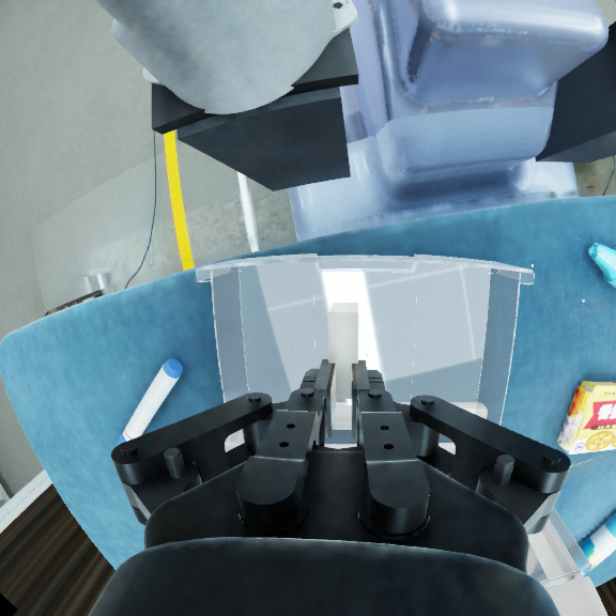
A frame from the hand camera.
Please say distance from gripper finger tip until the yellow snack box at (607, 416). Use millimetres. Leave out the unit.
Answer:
279
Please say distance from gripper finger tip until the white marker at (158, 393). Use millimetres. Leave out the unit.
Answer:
196
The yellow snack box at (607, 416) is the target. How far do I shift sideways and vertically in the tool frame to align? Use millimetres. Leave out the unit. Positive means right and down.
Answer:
(253, 88)
